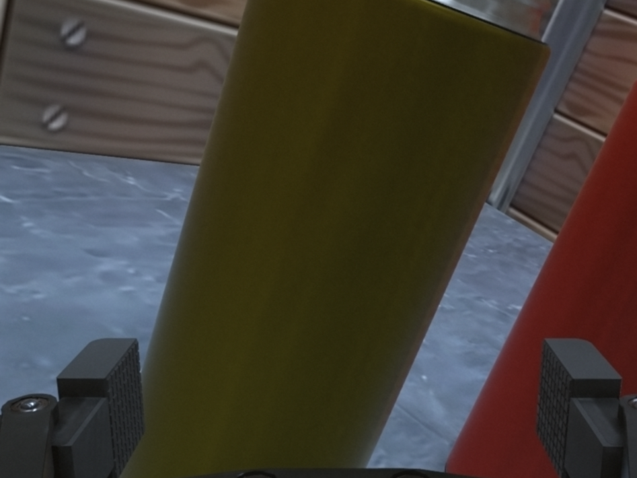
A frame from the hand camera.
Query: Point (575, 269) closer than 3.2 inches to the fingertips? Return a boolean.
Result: False
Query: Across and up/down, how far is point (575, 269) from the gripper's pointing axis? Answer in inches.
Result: Right by 3.6 inches, down by 0.8 inches.
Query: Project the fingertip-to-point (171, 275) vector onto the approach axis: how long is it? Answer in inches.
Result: 2.0 inches.
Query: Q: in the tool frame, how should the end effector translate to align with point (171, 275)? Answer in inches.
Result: Left by 1.6 inches, up by 0.3 inches.
